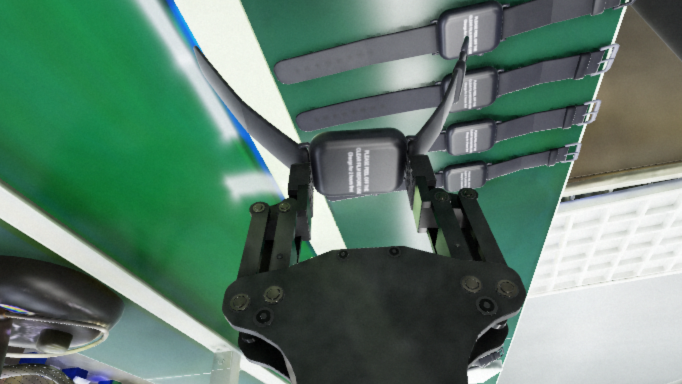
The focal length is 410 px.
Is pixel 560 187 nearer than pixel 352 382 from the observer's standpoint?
No

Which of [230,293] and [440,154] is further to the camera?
[440,154]

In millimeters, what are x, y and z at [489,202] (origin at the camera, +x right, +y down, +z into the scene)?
(164, 12, 448)

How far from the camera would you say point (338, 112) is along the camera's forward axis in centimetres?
33.4

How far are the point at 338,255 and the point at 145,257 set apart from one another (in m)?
0.47

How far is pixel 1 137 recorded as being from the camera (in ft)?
1.15

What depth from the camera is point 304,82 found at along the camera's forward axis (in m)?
0.31

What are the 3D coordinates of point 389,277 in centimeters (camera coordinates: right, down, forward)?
(1.5, 2.6, 12.5)

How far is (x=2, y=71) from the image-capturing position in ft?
0.98

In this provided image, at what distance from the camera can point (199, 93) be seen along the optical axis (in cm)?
32.0

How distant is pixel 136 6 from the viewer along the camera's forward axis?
263mm

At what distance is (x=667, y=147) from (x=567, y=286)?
359 mm

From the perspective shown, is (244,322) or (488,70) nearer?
(244,322)

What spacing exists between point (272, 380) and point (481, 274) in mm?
1022

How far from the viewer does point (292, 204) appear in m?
0.16

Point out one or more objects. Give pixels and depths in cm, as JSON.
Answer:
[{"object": "black desk fan", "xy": [49, 311], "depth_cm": 52.1}, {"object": "black smartwatch", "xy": [342, 168], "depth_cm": 17.6}]

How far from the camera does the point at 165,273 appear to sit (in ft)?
1.83

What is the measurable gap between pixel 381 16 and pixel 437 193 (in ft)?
0.55
